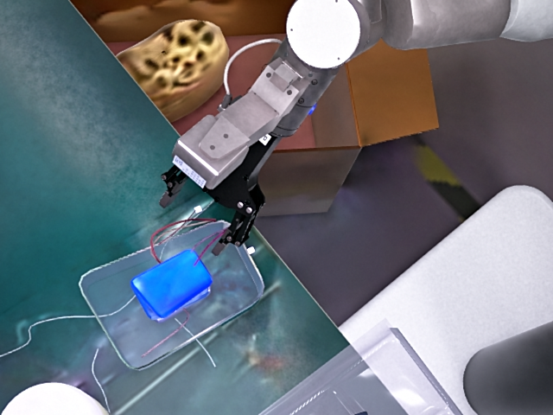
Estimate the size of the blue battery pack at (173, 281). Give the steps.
Physical span ≈ 7.4 cm
Opposite edges: (144, 301), (203, 262)
Span in pixels = sqrt((203 - 144)^2 + (301 - 262)^2) = 71 px
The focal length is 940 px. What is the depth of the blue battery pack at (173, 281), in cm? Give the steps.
Depth = focal length * physical span / span in pixels = 940 * 7.4 / 71 = 98.0 cm
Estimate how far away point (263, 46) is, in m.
1.926
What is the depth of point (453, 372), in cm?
152.3
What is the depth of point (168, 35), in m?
1.642
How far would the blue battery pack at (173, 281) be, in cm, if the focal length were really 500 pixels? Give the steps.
Depth = focal length * physical span / span in pixels = 500 * 7.4 / 71 = 52.1 cm
